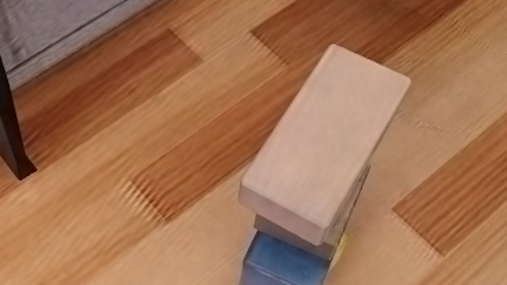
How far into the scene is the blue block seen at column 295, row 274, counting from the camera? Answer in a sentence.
In camera coordinates, the blue block seen at column 295, row 274 has a depth of 10.2 in.
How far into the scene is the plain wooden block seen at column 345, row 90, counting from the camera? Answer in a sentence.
In camera coordinates, the plain wooden block seen at column 345, row 90 has a depth of 8.9 in.
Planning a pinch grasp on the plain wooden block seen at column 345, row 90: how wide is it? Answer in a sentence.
The plain wooden block seen at column 345, row 90 is roughly 1.1 in across.
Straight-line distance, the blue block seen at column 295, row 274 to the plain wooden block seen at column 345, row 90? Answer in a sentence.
The direct distance between the blue block seen at column 295, row 274 and the plain wooden block seen at column 345, row 90 works out to 2.8 in.
